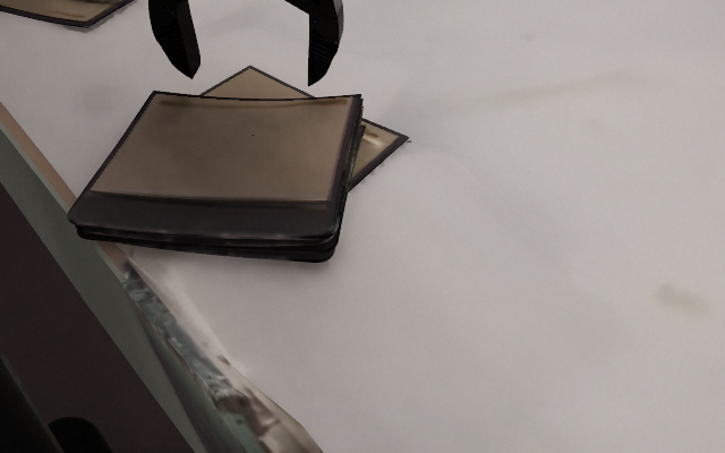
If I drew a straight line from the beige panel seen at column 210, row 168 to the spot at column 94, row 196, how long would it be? 8.4 cm
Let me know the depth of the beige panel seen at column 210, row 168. 49.8 cm
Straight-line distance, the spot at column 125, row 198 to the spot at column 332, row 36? 19.6 cm
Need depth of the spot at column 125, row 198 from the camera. 48.1 cm
